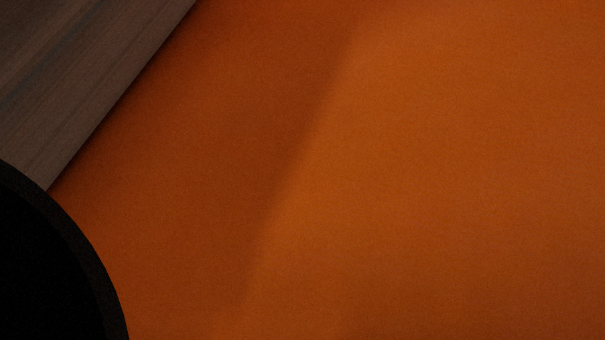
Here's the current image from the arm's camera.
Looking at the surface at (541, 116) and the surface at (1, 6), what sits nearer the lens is the surface at (1, 6).
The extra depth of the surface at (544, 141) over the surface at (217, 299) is 0.03 m.
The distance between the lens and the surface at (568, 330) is 0.12 m.
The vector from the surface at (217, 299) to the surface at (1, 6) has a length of 0.05 m.
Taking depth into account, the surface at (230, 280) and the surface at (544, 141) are 0.07 m apart.
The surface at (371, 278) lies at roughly 0.13 m from the camera.
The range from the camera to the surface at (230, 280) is 0.12 m.
